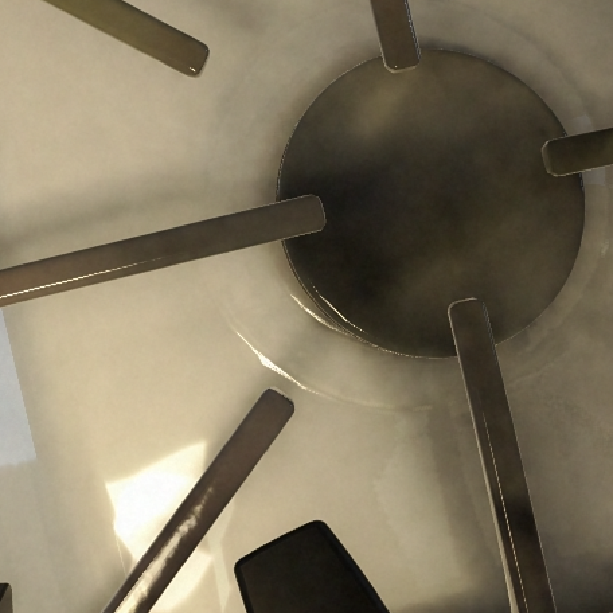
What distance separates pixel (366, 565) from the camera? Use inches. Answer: 11.2 in
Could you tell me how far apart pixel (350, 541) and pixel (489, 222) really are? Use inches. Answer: 3.2 in
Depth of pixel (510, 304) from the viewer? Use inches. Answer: 10.3 in
